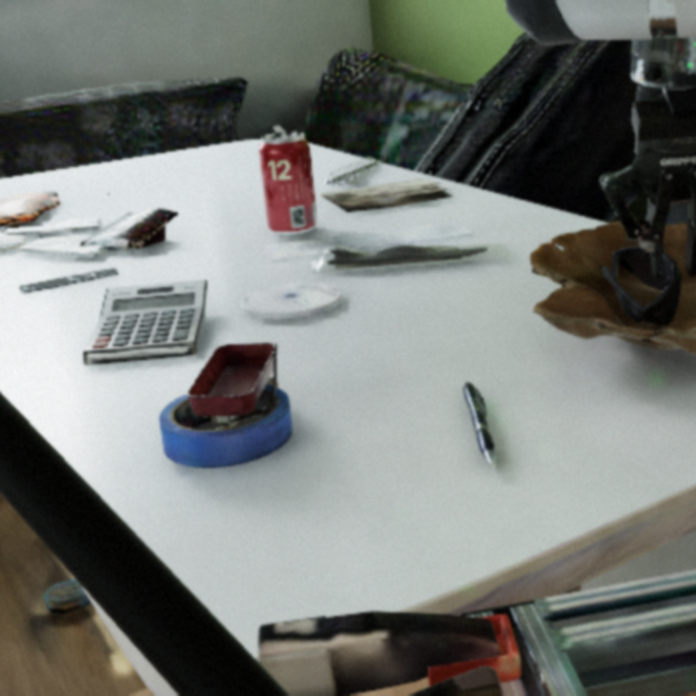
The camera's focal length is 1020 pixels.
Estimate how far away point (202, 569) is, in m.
0.607
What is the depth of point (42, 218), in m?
1.488
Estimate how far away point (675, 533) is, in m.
0.667
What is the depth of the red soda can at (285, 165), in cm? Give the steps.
Real size ~ 13.9 cm
Opposite edges: (280, 125), (294, 232)
Apparent size = sqrt((294 - 280)**2 + (232 - 125)**2) = 108 px
Distance = focal length * real size / apparent size = 1020 * 13.9 / 108 = 131.3 cm
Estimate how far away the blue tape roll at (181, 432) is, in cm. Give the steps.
Real size ~ 9.3 cm
Opposite edges: (162, 434), (292, 424)
Apparent size = sqrt((292 - 162)**2 + (434 - 424)**2) = 130 px
Distance = focal length * real size / apparent size = 1020 * 9.3 / 130 = 73.0 cm
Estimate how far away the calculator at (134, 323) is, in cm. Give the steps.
Real size ~ 10.3 cm
Opposite edges: (95, 327), (205, 317)
Apparent size = sqrt((205 - 95)**2 + (327 - 317)**2) = 110 px
Distance = focal length * real size / apparent size = 1020 * 10.3 / 110 = 95.5 cm
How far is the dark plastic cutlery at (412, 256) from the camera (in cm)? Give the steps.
Real size ~ 22.7 cm
Opposite edges: (311, 259), (511, 254)
Apparent size = sqrt((511 - 311)**2 + (259 - 254)**2) = 200 px
Distance = focal length * real size / apparent size = 1020 * 22.7 / 200 = 115.8 cm
